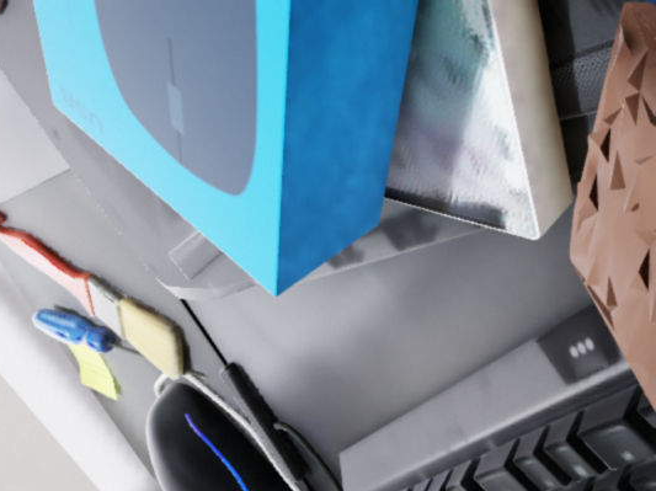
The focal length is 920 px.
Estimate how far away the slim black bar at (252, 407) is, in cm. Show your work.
Real span: about 7.8 cm
Edge pixels: (225, 365), (299, 481)
Span in pixels = sqrt((299 - 225)^2 + (481 - 365)^2) = 138 px
Distance from the camera = focal length * real span / span in pixels = 920 * 7.8 / 138 = 52.0 cm
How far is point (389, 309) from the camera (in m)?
0.364
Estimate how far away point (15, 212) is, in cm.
60.6
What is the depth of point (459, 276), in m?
0.320
